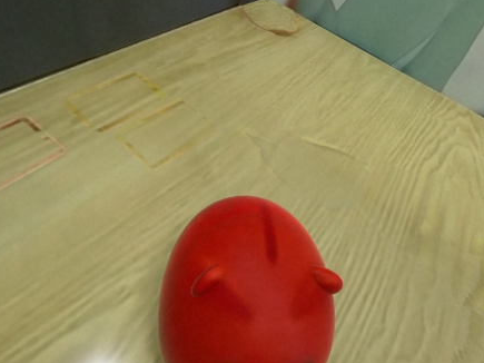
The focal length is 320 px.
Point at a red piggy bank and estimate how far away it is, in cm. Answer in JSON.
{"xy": [235, 293], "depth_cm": 15.3}
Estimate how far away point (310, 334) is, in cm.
15.6
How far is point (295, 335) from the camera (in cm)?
15.2
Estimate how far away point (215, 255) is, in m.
0.16
